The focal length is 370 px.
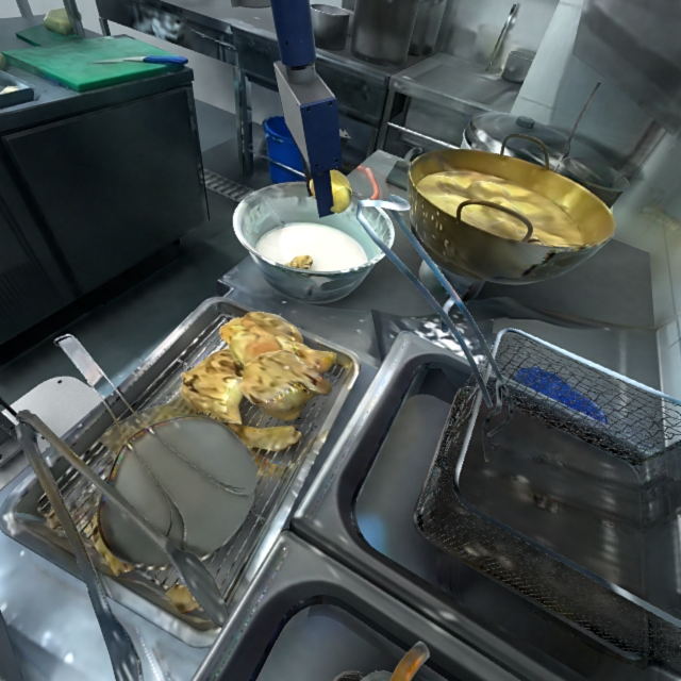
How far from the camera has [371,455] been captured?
1.197 feet

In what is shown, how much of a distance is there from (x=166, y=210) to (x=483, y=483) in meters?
1.72

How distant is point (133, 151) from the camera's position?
1.38 metres

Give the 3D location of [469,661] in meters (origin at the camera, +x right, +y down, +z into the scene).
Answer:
(0.095, 0.235, 0.275)

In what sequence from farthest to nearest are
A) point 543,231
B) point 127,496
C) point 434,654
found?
point 543,231, point 127,496, point 434,654

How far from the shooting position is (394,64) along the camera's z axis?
6.391ft

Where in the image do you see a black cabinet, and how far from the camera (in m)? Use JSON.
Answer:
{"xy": [95, 203], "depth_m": 1.349}

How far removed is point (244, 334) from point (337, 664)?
0.38 m

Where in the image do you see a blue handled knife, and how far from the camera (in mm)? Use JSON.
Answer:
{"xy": [154, 57], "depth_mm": 1338}

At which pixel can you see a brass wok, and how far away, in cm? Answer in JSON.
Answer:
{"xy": [452, 192], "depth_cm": 75.9}

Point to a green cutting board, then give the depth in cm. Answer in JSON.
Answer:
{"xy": [61, 62], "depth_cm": 123.2}

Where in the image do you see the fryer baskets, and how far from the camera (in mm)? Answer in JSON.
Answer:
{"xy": [587, 558], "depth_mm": 333}

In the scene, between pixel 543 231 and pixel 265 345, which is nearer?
pixel 265 345

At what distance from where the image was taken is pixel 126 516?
404 mm

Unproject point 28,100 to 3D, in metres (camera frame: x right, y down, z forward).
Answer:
(-0.901, -0.692, 1.081)

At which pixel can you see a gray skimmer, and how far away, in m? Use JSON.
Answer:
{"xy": [190, 458], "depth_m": 0.448}

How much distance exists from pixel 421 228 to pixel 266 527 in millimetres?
539

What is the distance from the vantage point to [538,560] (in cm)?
32.6

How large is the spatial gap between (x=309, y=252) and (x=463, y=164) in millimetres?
404

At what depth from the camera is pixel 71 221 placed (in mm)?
1306

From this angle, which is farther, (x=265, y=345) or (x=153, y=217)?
(x=153, y=217)

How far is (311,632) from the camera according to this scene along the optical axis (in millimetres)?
318

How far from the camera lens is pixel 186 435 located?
0.45 m
